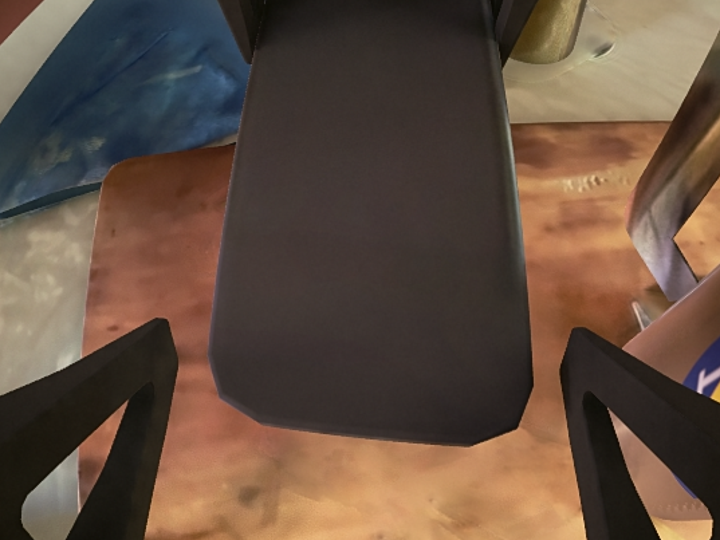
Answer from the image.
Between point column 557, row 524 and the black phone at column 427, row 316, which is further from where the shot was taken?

I think point column 557, row 524.

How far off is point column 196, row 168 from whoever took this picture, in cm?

Around 28 cm.

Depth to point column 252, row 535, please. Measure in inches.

I'd say 8 in.

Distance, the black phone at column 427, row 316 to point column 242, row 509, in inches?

It's about 6 in.

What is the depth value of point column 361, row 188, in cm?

Depth: 13 cm.

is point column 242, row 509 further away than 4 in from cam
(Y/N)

Y

